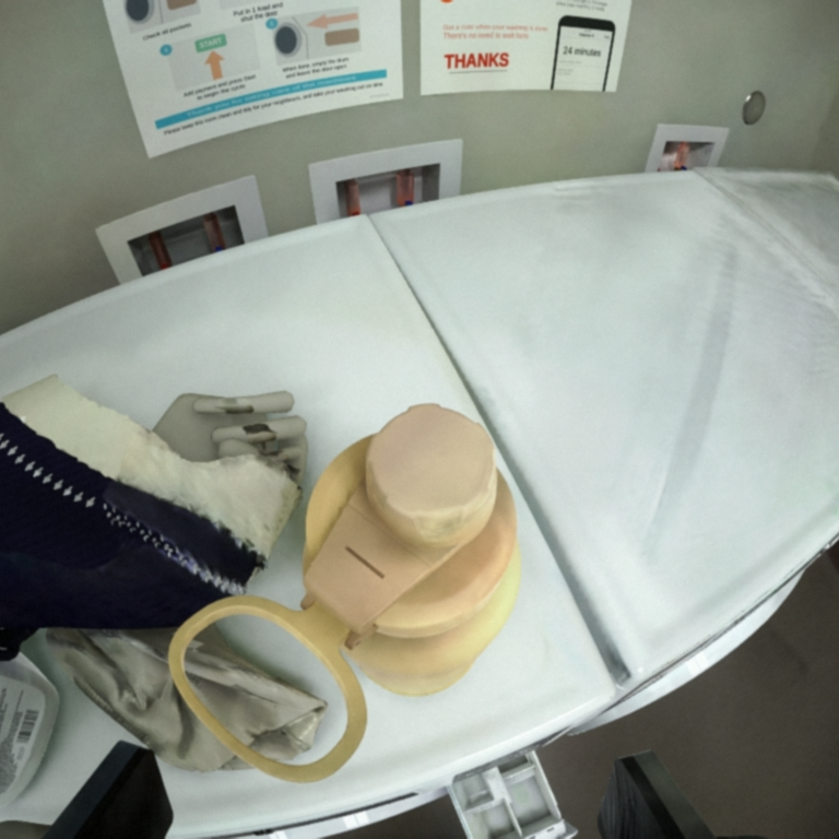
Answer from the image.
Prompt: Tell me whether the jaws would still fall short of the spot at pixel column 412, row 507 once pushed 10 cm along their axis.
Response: No

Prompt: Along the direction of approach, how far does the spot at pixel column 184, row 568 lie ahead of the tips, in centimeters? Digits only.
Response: 19.8

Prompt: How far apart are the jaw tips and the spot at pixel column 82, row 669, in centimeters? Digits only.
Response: 33.6

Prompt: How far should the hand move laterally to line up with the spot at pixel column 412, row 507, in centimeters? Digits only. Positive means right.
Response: 0.7

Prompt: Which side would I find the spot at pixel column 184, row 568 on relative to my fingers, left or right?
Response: left

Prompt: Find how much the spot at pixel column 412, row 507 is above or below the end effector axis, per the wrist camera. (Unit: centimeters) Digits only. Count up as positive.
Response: 4.3

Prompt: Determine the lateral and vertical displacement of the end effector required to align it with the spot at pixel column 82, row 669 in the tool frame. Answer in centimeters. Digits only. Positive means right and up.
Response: [-23.8, -12.9]

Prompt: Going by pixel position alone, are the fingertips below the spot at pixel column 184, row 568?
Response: Yes

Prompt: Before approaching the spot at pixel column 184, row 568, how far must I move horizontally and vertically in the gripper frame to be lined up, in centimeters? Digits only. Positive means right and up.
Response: [-13.4, -3.4]

